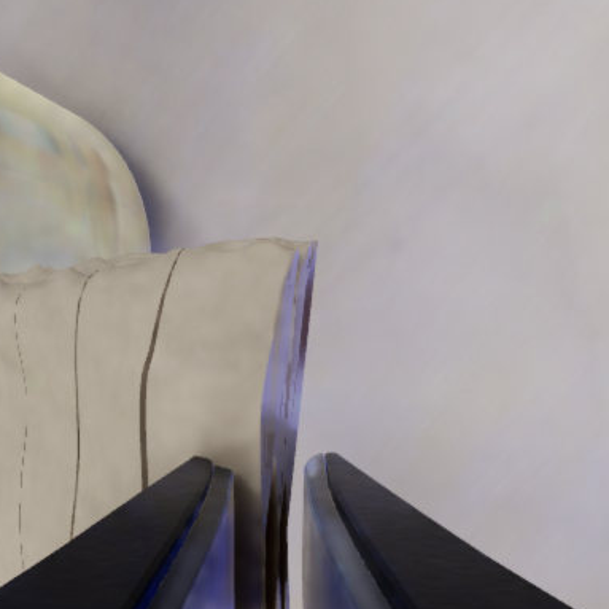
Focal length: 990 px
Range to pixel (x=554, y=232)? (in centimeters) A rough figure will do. 21 cm
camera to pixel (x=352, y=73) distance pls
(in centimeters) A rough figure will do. 23 cm
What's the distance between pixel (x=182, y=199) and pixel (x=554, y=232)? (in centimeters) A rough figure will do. 9 cm
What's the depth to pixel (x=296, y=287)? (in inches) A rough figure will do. 4 in
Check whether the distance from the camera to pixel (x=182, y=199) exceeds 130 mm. Yes
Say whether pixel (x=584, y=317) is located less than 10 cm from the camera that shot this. No
